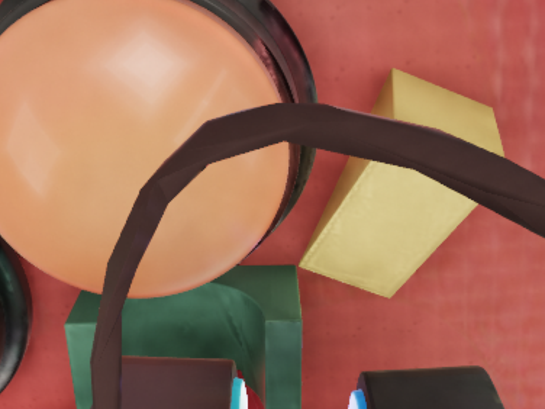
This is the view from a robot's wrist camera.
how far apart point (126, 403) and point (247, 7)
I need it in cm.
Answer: 8.9 cm
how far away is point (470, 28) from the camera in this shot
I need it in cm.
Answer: 16.1 cm
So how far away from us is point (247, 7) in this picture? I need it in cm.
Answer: 14.6 cm
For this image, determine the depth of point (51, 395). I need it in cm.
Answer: 20.5 cm
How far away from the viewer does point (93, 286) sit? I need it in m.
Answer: 0.150 m
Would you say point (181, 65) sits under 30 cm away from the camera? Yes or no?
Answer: yes
